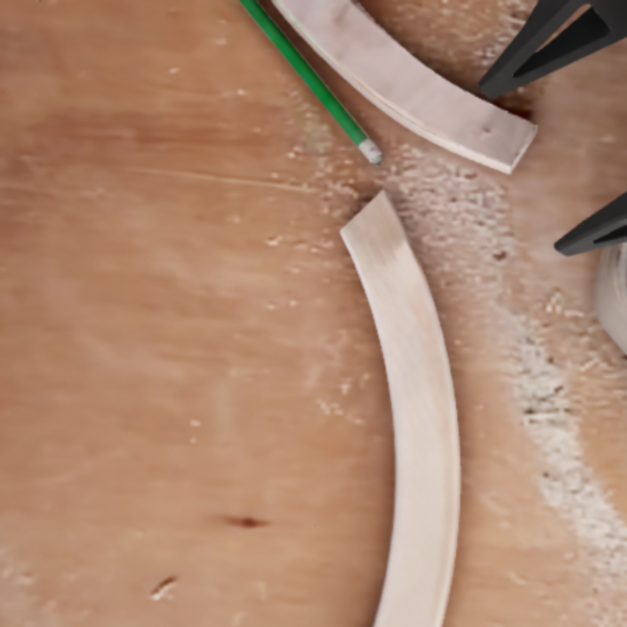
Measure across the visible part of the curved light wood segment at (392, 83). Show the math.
Actual span ≈ 3.3 cm
Edge pixels: (377, 106), (412, 56)
Span in pixels = √((412 - 377)² + (106 - 56)²) = 61 px
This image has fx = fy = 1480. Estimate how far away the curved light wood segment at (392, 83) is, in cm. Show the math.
Distance = focal length × actual span / span in pixels = 1480 × 3.3 / 61 = 80.1 cm
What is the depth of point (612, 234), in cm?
61.8
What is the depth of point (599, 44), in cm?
64.6
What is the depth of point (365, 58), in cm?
80.6
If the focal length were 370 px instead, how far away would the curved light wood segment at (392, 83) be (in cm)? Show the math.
Distance = focal length × actual span / span in pixels = 370 × 3.3 / 61 = 20.0 cm
